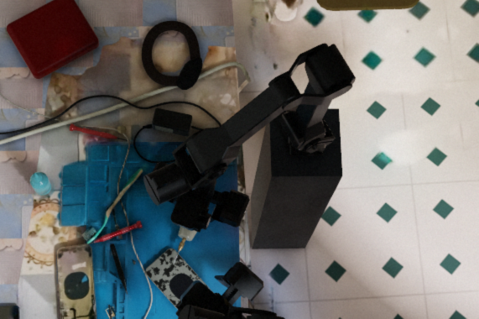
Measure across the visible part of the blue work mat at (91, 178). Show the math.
True size ≈ 17.1 cm
Opposite edges: (83, 226), (98, 142)
Size in the image = √((98 - 83)² + (226 - 142)²) = 85 px
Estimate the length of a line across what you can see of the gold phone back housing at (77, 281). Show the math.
True size ≈ 6.9 cm
Opposite edges: (58, 283), (94, 280)
Size in the image = √((94 - 58)² + (283 - 280)²) = 36 px
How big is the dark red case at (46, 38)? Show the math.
True size ≈ 14.9 cm
Opposite edges: (20, 53), (85, 18)
Size in the image = √((85 - 20)² + (53 - 18)²) = 74 px
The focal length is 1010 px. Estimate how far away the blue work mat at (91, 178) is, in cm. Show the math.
Depth = focal length · true size / size in the image = 1010 · 17.1 / 85 = 203.2 cm
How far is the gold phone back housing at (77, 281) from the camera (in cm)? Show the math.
Depth = focal length · true size / size in the image = 1010 · 6.9 / 36 = 193.6 cm
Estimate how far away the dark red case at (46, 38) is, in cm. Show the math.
Depth = focal length · true size / size in the image = 1010 · 14.9 / 74 = 203.4 cm
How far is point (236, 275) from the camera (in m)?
1.701
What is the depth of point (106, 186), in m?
1.965
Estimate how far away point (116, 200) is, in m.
1.947
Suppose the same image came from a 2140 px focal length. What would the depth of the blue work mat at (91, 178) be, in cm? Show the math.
Depth = focal length · true size / size in the image = 2140 · 17.1 / 85 = 430.5 cm
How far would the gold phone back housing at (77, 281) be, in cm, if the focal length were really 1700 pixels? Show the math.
Depth = focal length · true size / size in the image = 1700 · 6.9 / 36 = 325.8 cm
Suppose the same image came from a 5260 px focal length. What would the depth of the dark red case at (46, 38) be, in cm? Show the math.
Depth = focal length · true size / size in the image = 5260 · 14.9 / 74 = 1059.1 cm
